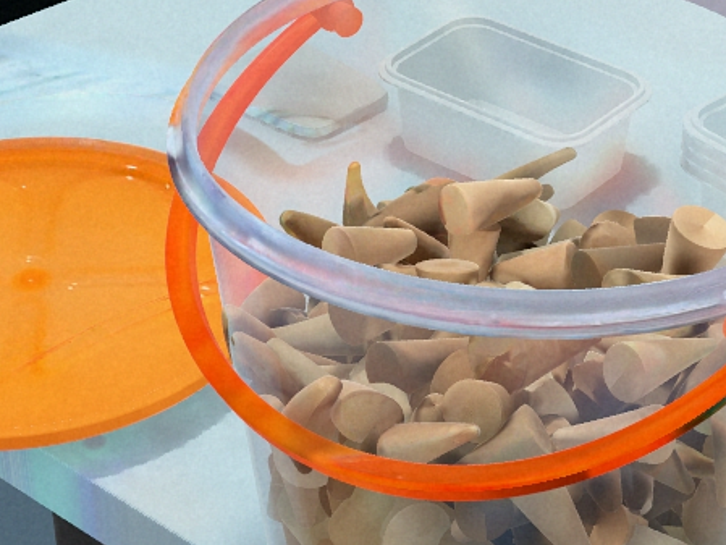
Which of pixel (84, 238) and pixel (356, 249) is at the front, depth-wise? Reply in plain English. Pixel (356, 249) is closer to the camera.
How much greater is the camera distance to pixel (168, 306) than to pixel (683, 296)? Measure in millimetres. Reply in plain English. Around 297 millimeters, I think.
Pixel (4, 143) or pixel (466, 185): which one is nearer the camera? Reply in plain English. Pixel (466, 185), I think.
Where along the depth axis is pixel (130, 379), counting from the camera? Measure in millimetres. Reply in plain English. The depth is 815 millimeters.
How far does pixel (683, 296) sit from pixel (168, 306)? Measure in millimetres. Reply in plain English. Just about 337 millimeters.
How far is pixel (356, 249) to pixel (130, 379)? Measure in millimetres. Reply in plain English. About 168 millimeters, straight-line.
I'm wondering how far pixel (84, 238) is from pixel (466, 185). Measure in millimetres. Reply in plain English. About 238 millimeters.
